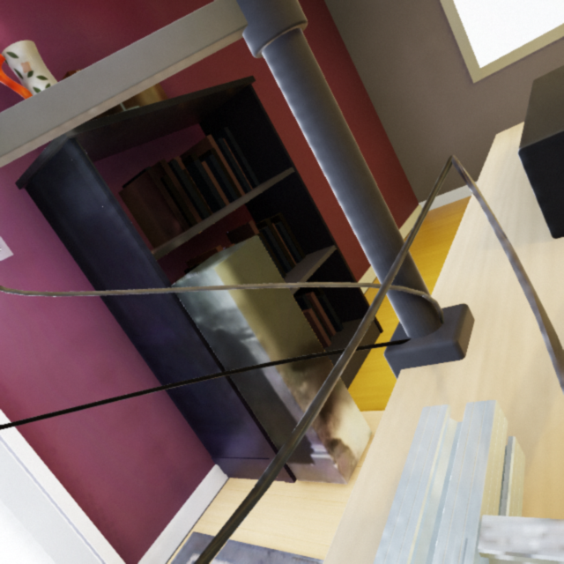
From the viewpoint of this photo, pixel (561, 340) is 0.28 m away.
As far as I can tell, pixel (519, 528) is 0.15 m from the camera.
Along the camera's viewing axis, pixel (193, 317) is 1.37 m out.
Pixel (40, 448) sits 1.33 m from the camera.
Pixel (36, 441) is at a depth of 1.33 m.
